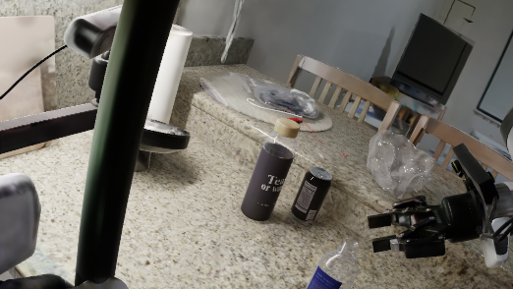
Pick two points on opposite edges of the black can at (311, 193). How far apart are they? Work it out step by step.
Real size ~ 13.4 cm
Opposite edges: (300, 221), (323, 168)
Size in pixels = sqrt((323 - 300)**2 + (221 - 168)**2) = 58 px
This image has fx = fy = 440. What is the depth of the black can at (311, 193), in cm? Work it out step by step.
Distance from the camera = focal length * real size / size in pixels = 440 * 13.4 / 58 = 101.7 cm
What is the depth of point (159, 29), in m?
0.20
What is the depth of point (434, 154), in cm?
160.9
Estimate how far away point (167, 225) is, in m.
0.84
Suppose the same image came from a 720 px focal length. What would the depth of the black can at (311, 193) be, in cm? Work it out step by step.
Distance from the camera = focal length * real size / size in pixels = 720 * 13.4 / 58 = 166.3 cm
